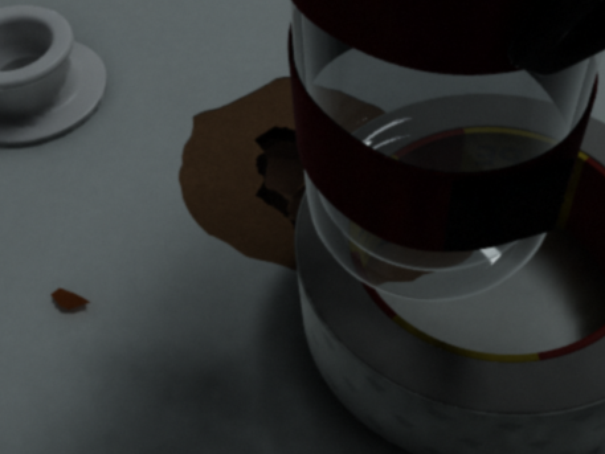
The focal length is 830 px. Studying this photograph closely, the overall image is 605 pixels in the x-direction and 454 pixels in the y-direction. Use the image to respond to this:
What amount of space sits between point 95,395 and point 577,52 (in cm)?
17.7

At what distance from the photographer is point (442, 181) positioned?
0.487 ft

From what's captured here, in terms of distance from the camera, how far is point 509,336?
24.9cm

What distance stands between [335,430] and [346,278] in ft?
0.15

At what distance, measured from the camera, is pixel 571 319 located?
0.25m

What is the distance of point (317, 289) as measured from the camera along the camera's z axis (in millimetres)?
223

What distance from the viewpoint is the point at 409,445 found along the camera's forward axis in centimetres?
22.4

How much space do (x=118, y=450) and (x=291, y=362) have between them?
0.06 meters

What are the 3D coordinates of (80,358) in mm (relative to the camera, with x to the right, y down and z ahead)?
(-67, 40, 255)

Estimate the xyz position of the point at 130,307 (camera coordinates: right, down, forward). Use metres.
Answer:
(-0.054, 0.026, 0.266)

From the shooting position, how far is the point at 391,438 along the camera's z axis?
0.23m

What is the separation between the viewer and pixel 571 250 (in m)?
0.27

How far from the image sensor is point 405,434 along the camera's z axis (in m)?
0.22

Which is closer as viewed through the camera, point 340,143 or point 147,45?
point 340,143

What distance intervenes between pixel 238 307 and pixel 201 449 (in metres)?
0.05

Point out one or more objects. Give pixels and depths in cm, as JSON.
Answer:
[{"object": "white round container", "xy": [11, 46], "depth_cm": 33.1}]
